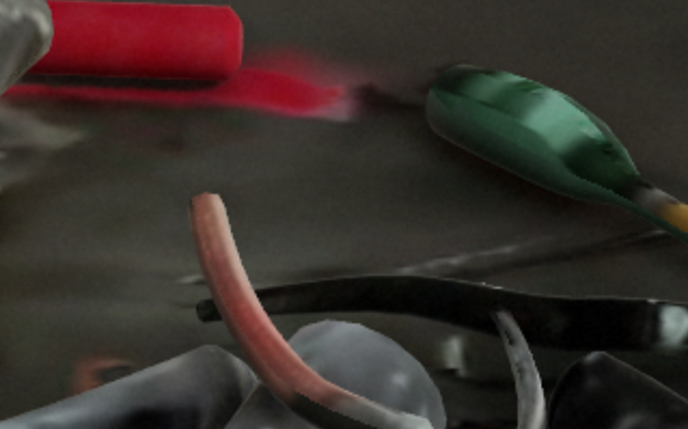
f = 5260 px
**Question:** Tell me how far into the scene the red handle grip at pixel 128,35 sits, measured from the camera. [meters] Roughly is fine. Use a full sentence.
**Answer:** Judging by eye, the red handle grip at pixel 128,35 is 1.4 metres from the camera.

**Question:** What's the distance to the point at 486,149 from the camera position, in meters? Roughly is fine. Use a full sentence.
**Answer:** The distance between the lens and the point at 486,149 is 1.3 metres.

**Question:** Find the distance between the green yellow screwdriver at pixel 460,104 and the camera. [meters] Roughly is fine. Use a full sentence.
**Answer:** Judging by eye, the green yellow screwdriver at pixel 460,104 is 1.4 metres from the camera.

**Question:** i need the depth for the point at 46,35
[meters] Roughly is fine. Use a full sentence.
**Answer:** The z-distance from the camera to the point at 46,35 is 1.3 metres.

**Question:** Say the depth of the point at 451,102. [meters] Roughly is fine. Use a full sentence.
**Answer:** The camera is separated from the point at 451,102 by 1.4 metres.

